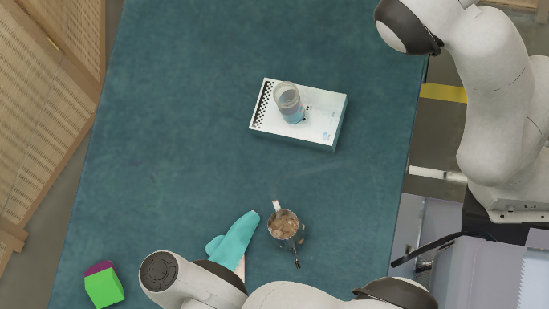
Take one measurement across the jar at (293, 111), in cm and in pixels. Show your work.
Real size ≈ 5.1 cm
Endpoints: (281, 116), (304, 107)
Size in pixels = sqrt((304 - 281)^2 + (116 - 107)^2) = 25 px
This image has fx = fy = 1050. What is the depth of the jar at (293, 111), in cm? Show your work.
Distance = focal length * real size / size in pixels = 1050 * 5.1 / 25 = 214.2 cm
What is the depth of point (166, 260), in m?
1.71
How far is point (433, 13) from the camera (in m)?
1.56
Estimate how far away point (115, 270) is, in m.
2.23
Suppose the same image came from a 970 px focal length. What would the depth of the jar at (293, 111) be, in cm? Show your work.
Distance = focal length * real size / size in pixels = 970 * 5.1 / 25 = 197.9 cm
